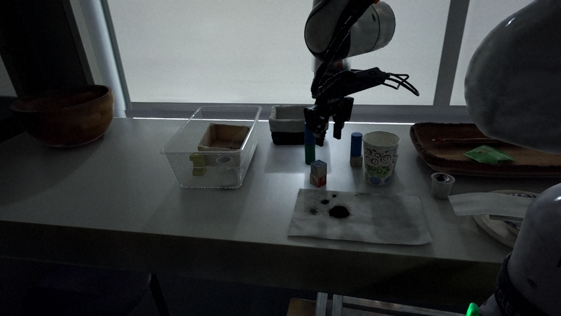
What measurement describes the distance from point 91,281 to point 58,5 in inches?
37.78

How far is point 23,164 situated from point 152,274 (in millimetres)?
539

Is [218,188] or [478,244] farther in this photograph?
[218,188]

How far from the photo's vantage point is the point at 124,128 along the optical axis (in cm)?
126.8

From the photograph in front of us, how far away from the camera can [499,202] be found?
679mm

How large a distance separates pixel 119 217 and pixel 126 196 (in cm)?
8.7

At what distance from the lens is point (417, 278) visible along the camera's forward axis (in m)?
0.650

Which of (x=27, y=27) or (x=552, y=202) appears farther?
(x=27, y=27)

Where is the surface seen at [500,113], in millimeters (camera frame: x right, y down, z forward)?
(158, -32, 245)

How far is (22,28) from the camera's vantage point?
1.286 meters

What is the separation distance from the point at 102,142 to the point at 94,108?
0.433ft

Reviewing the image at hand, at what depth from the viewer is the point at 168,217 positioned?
2.521ft

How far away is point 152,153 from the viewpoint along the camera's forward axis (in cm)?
106.5

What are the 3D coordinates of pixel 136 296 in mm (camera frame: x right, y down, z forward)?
(-425, 408, 1008)

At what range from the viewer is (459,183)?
83.3cm

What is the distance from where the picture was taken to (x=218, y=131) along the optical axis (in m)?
1.029

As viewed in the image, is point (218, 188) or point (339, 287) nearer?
point (339, 287)
